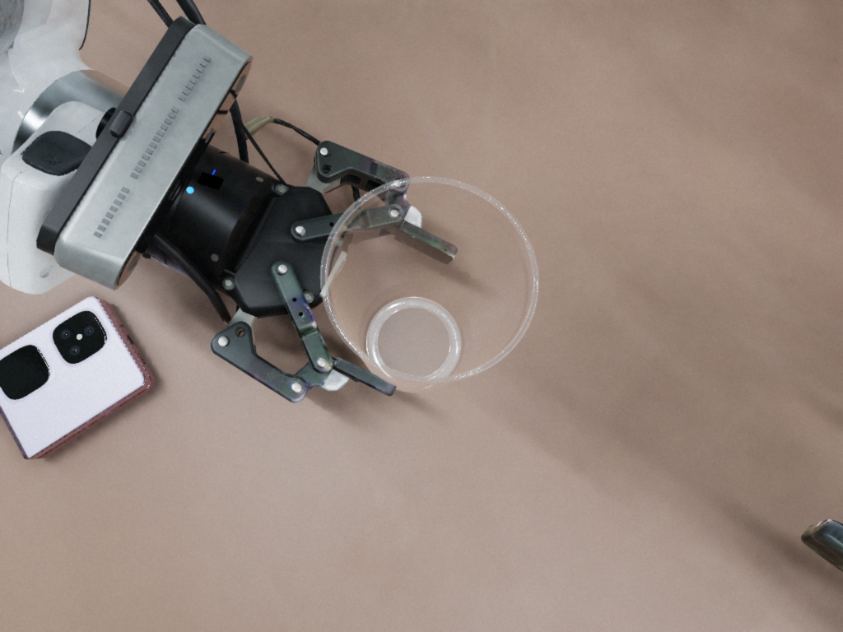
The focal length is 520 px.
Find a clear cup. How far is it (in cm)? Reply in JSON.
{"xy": [453, 301], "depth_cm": 35.8}
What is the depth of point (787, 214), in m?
0.403
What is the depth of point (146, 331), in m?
0.366
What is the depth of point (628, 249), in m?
0.392
